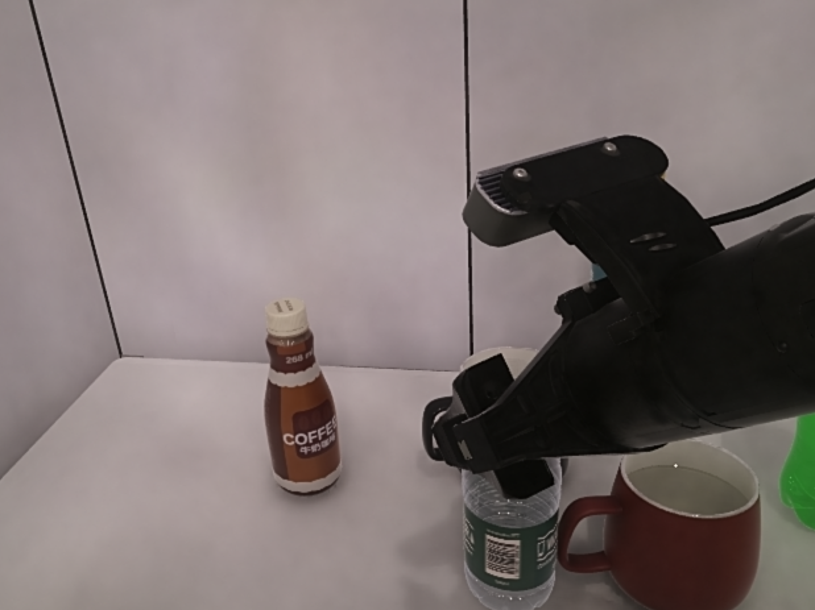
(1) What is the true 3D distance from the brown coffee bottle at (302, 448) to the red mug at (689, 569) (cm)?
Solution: roughly 27.9 centimetres
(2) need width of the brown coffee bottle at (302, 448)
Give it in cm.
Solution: roughly 5.7 centimetres
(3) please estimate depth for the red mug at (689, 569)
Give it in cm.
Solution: roughly 44.7 centimetres
